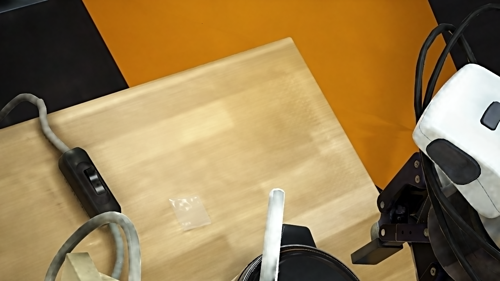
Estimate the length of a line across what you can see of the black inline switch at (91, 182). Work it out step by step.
Physical size ≈ 2.4 cm
Edges: (75, 193), (101, 176)
Size in the image = √((101 - 75)² + (193 - 176)²) = 31 px
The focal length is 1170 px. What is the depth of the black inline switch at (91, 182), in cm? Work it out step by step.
Distance = focal length × physical size / size in the image = 1170 × 2.4 / 31 = 90.6 cm
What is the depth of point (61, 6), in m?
1.874
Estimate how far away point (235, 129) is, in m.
0.993
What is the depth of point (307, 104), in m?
1.042
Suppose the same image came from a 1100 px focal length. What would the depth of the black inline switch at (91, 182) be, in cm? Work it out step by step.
Distance = focal length × physical size / size in the image = 1100 × 2.4 / 31 = 85.2 cm
